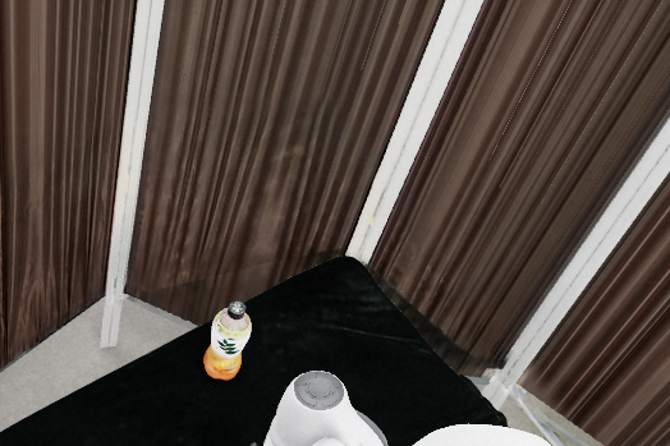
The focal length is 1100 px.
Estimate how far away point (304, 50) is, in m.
1.92
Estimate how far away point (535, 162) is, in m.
2.05
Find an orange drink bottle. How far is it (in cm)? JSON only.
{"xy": [220, 352], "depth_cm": 194.3}
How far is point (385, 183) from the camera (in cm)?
208.7
